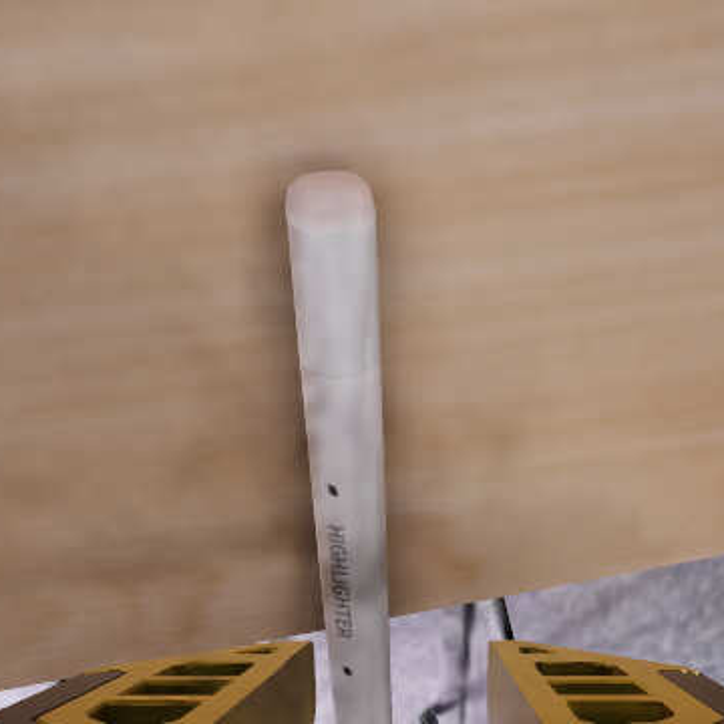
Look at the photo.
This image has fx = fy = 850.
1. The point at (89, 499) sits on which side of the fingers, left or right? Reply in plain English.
Left, no doubt.
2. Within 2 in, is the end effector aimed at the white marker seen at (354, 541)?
yes
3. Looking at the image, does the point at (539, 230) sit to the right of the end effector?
yes
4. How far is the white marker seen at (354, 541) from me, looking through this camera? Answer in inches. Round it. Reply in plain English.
I'd say 6 in.
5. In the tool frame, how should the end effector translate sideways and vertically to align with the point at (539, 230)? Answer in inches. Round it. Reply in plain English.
Shift 1 in right and 3 in up.
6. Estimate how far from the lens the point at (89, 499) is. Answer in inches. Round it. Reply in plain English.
6 in from the camera.
